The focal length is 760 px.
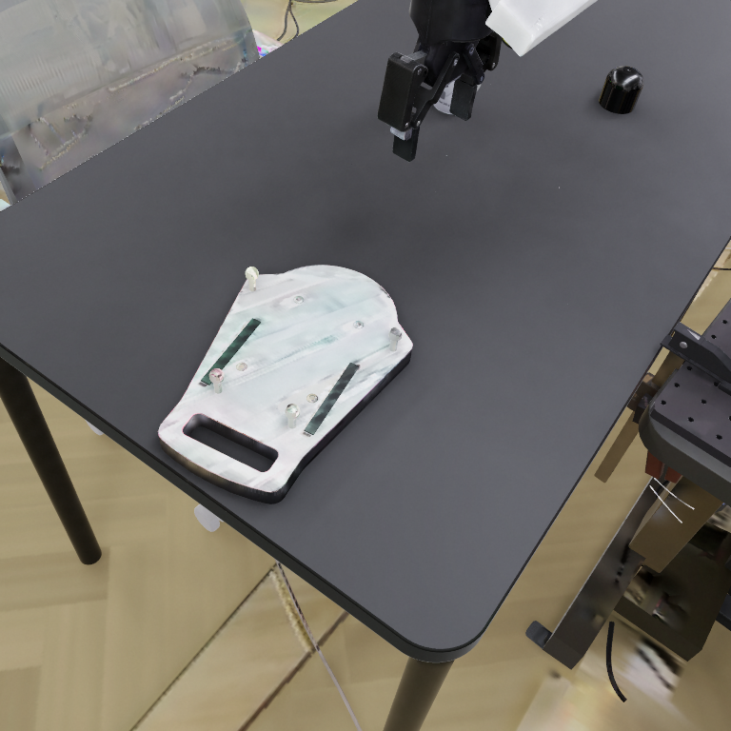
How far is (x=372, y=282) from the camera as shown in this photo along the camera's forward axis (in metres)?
0.808

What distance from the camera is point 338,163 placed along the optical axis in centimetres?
96.8

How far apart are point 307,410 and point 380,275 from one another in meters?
0.217

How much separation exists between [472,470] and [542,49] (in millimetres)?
786

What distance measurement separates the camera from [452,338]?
2.612 ft

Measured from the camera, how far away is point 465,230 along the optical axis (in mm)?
905

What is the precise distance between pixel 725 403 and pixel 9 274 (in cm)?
75.1

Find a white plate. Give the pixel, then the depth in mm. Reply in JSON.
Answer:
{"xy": [309, 370], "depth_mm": 727}

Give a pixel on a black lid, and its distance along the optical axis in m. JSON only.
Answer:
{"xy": [622, 80], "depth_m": 1.059}

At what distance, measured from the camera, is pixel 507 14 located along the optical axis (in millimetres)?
546

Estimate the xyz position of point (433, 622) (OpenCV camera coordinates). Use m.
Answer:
(0.054, 0.204, 0.605)

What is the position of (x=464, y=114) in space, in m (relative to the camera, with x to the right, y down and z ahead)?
(0.097, -0.246, 0.749)

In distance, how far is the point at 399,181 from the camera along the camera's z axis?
95.5cm

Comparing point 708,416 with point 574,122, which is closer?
point 708,416

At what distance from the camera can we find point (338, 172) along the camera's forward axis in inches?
37.63

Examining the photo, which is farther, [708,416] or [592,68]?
[592,68]

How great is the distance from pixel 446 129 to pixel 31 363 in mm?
613

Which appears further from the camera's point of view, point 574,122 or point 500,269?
point 574,122

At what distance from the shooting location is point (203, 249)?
0.851m
